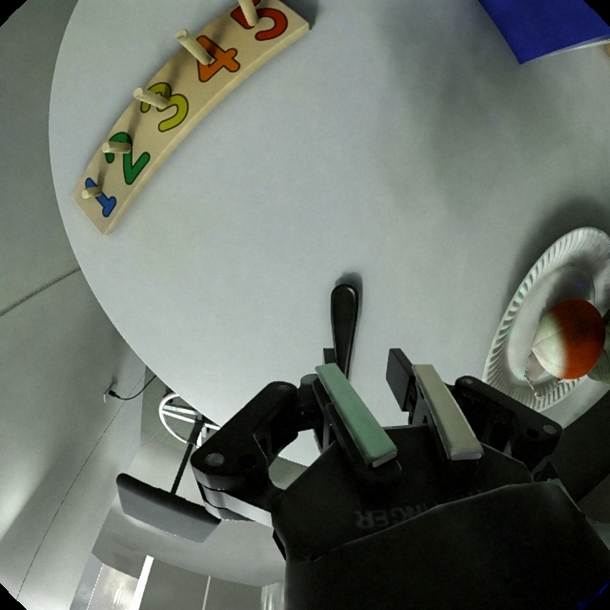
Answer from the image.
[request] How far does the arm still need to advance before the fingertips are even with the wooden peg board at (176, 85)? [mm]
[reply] ~10 mm
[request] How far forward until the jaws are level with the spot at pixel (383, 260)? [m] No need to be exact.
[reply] ~0.04 m
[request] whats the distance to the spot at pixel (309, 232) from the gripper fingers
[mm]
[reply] ~93 mm
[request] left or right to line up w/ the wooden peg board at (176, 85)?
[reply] Left
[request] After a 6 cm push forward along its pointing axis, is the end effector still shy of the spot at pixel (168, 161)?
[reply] No
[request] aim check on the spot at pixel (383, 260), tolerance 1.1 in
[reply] No
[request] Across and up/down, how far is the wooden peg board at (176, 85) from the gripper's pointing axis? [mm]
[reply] 117 mm left, then 181 mm up
